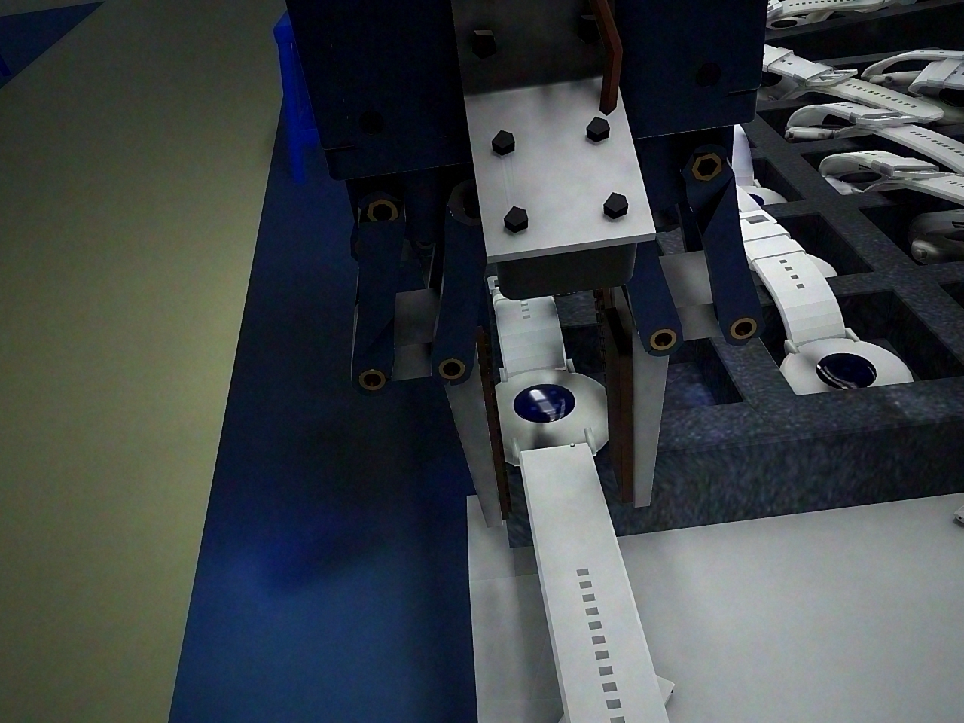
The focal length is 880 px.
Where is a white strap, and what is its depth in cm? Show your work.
Location: (595, 575)
Opposite edges: (543, 596), (628, 580)
Span in pixels = √((628 − 543)² + (596 − 580)²) = 86 px
Physical span ≈ 2.1 cm
Depth = focal length × physical span ÷ span in pixels = 880 × 2.1 ÷ 86 = 21.5 cm
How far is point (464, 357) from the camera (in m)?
0.200
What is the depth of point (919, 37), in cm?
67.9
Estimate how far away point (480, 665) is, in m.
0.251
